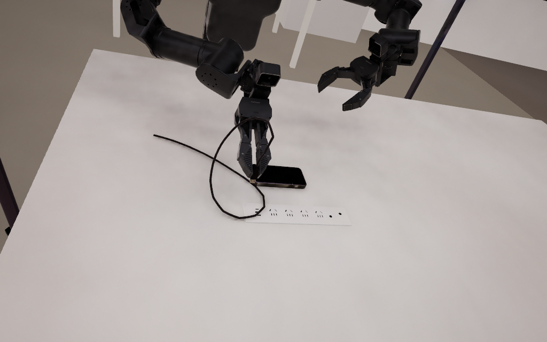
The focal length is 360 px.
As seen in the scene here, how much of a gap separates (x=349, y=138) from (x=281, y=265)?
2.128 ft

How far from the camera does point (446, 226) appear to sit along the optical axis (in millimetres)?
1037

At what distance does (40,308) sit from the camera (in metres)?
0.585

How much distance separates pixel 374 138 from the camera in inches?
52.58

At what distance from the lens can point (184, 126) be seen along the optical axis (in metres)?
1.073

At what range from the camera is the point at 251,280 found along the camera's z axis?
2.395 feet

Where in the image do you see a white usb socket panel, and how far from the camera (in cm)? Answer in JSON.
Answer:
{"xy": [324, 212], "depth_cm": 93.9}

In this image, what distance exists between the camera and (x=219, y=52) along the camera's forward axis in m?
0.861

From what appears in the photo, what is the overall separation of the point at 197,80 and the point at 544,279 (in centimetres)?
123.9

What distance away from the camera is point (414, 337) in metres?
0.728

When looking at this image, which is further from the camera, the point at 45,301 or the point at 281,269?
the point at 281,269

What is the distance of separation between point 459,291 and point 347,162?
485 millimetres

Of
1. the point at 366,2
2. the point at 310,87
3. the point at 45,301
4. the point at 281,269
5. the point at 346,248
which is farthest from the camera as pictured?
the point at 310,87

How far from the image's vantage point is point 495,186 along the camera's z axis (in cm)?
129.7

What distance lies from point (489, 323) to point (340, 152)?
2.028 ft

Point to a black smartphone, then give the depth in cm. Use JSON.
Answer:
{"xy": [278, 176], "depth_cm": 98.6}

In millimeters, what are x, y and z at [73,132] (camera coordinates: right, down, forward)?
(-518, -100, 928)

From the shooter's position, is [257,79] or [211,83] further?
[211,83]

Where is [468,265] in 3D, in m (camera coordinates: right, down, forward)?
(0.508, 0.247, 0.934)

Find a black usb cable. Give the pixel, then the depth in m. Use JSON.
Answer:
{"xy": [271, 130], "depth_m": 0.760}
